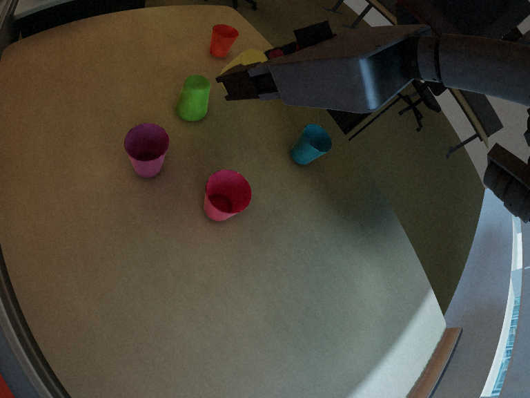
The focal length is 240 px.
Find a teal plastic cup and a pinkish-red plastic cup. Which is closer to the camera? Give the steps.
Teal plastic cup: at (307, 144), depth ≈ 49.6 cm
Pinkish-red plastic cup: at (218, 200), depth ≈ 45.0 cm
Compare the depths: 45.0 < 49.6
Closer to the camera: pinkish-red plastic cup
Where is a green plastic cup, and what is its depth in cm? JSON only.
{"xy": [197, 106], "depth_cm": 46.0}
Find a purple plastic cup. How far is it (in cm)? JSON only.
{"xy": [149, 159], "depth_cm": 42.0}
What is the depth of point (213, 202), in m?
0.444
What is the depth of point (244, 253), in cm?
43.6
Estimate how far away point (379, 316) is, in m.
0.508
